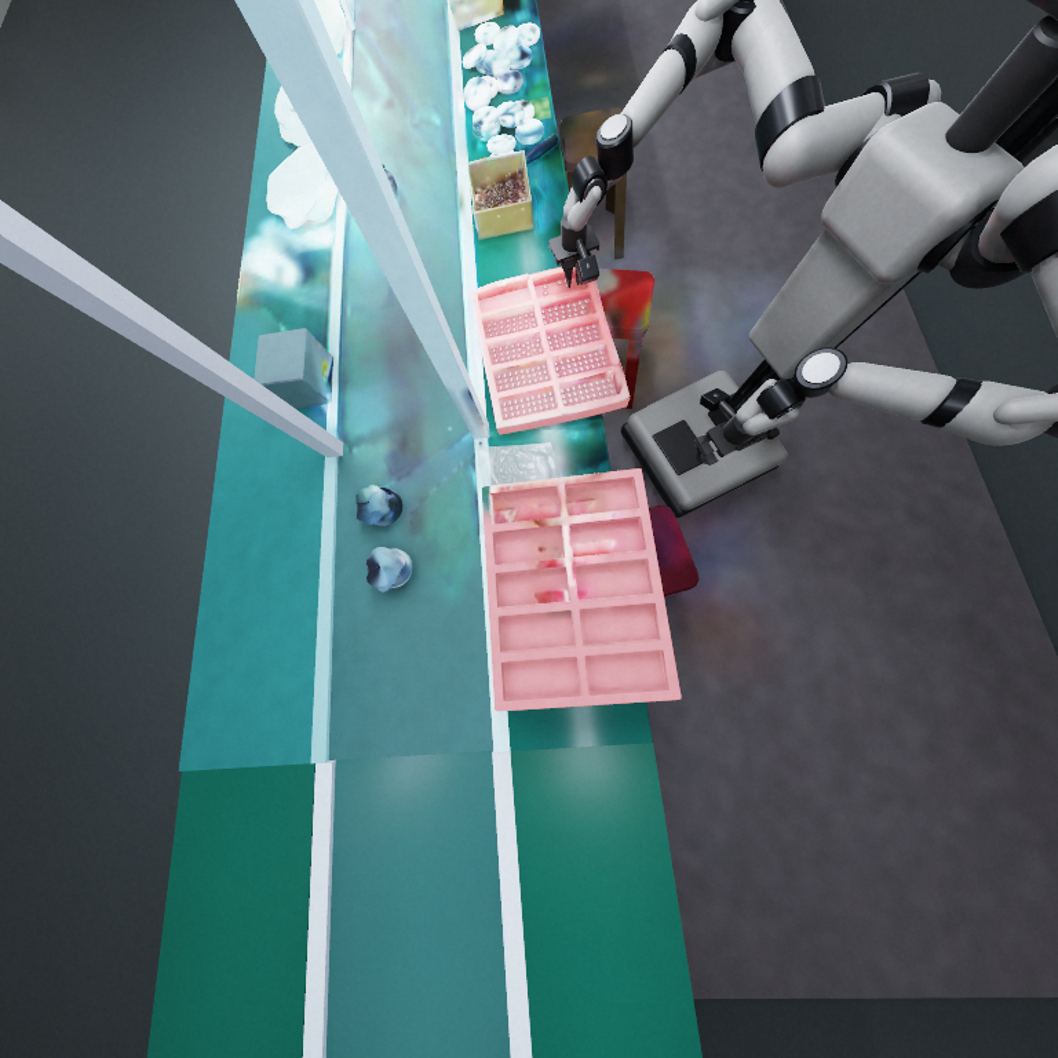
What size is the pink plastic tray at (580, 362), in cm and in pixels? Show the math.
Real span: about 31.2 cm
Opposite edges: (483, 360), (609, 334)
Span in the image = sqrt((609 - 483)^2 + (360 - 334)^2) = 129 px
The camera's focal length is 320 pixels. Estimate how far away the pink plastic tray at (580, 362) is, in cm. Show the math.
Depth = focal length * real span / span in the image = 320 * 31.2 / 129 = 77.4 cm
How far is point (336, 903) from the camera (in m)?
0.615
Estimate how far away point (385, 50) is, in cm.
113.4
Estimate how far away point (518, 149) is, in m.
0.964
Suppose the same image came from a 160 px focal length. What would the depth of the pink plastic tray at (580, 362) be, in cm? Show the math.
Depth = focal length * real span / span in the image = 160 * 31.2 / 129 = 38.7 cm
